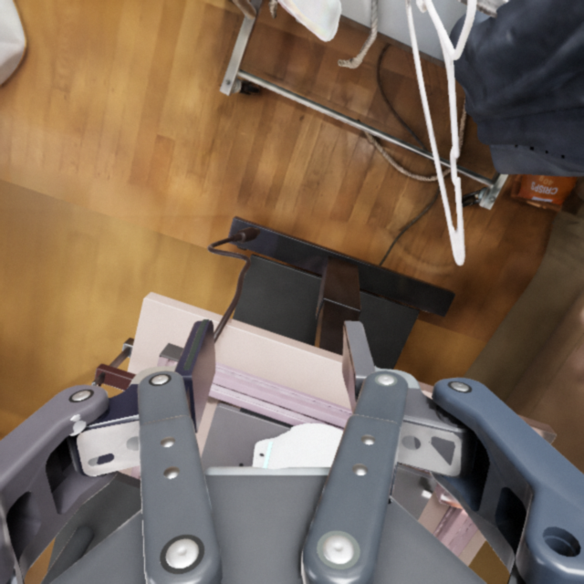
### The cord @ x=365, y=48 is how far from the camera?
82.5 centimetres

### Depth estimate for the metal clothes rack @ x=247, y=26, please.
108.1 centimetres

### What's the camera depth reading for the white hanger @ x=449, y=51?
46.2 centimetres

### Using depth, how far is the white hanger @ x=449, y=51 from the cord @ x=365, y=48?
41.2 centimetres

